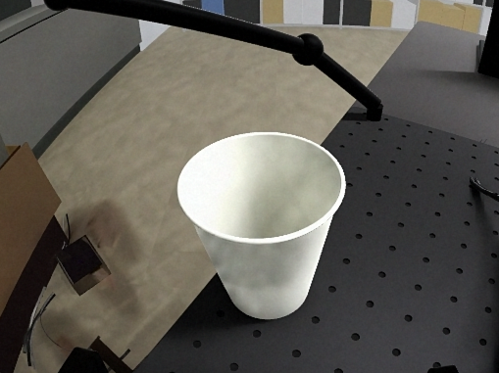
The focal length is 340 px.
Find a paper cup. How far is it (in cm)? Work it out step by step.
Position in the image: (263, 184)
Edge pixels: (232, 136), (311, 279)
Size in the image = sqrt((311 - 232)^2 + (279 - 136)^2) = 163 px
True size ≈ 10.2 cm
Depth = focal length * true size / size in the image = 340 * 10.2 / 163 = 21.3 cm
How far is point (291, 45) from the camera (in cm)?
36.2
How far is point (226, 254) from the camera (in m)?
0.160
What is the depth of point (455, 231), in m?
0.279
